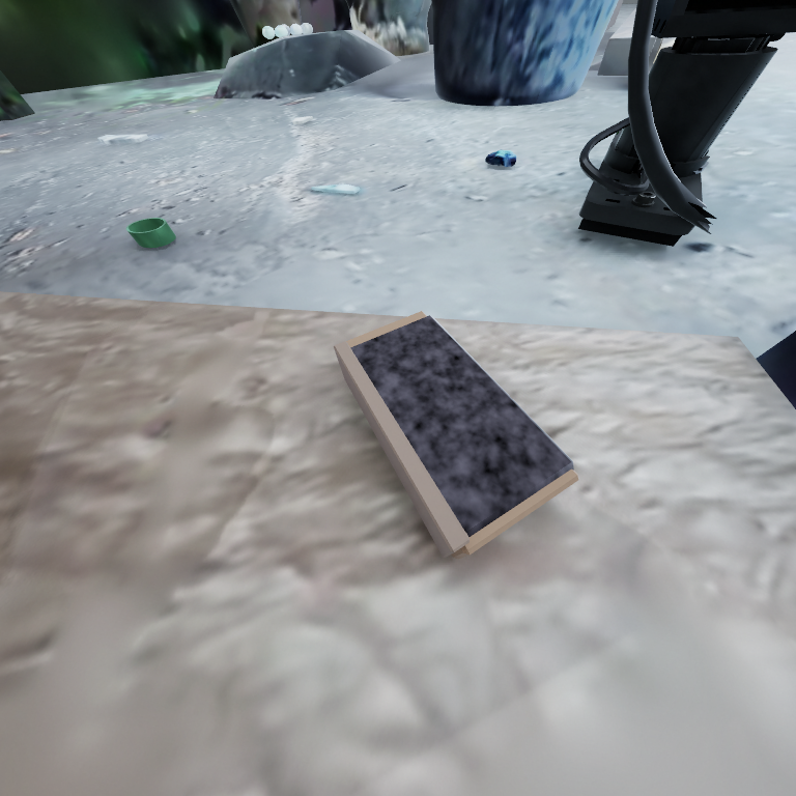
[request] Before I do anything, I need to know how wide the sanding block is. (Unit: mm)
[reply] Around 40 mm.
[request] Which is closer: the green bottle cap, the sanding block?
[reply] The sanding block.
[request] Tell me how long the sanding block is, end to end. (Unit: mm)
[reply] Around 73 mm.
[request] Between the sanding block near [455, 474] and the green bottle cap near [147, 228], what's the distance in mm?
[reply] Around 337 mm.
